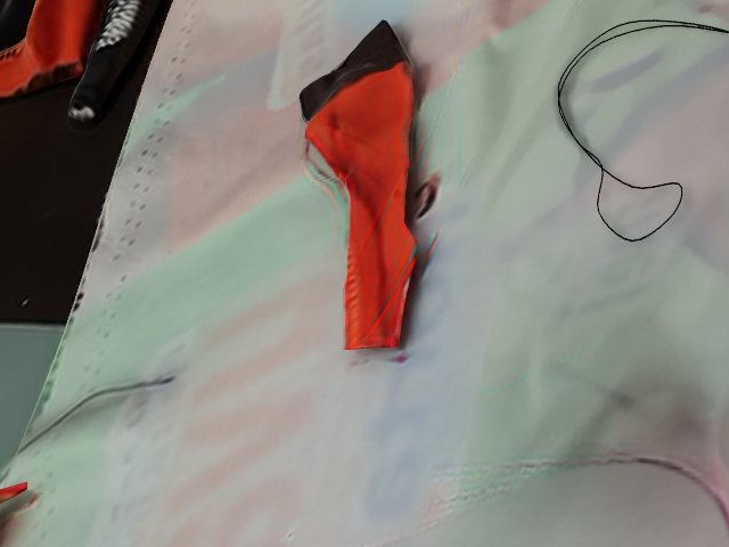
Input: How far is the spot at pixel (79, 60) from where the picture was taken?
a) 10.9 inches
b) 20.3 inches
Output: b
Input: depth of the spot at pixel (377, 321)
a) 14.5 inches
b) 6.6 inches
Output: a
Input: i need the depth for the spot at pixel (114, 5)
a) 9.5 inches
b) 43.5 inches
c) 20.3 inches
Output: c
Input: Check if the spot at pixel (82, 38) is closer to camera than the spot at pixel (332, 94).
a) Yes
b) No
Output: b
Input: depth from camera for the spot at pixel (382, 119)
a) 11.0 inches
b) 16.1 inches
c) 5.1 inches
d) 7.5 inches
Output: b
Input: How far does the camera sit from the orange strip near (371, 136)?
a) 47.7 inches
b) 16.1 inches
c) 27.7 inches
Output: b
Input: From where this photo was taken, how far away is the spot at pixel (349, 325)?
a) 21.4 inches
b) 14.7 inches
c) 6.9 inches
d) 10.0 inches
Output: b
